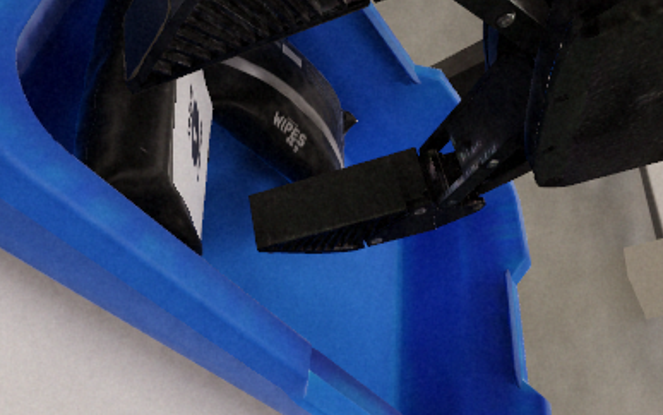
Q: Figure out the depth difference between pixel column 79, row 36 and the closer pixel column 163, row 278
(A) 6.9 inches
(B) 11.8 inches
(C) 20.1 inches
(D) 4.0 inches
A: (D) 4.0 inches
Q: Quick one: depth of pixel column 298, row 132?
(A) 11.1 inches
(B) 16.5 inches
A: (A) 11.1 inches
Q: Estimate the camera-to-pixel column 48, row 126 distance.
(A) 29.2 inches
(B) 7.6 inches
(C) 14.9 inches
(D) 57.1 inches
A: (B) 7.6 inches
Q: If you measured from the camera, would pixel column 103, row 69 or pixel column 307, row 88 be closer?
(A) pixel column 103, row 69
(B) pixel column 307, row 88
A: (A) pixel column 103, row 69
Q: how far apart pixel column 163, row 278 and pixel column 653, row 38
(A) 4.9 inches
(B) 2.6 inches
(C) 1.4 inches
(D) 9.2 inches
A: (A) 4.9 inches
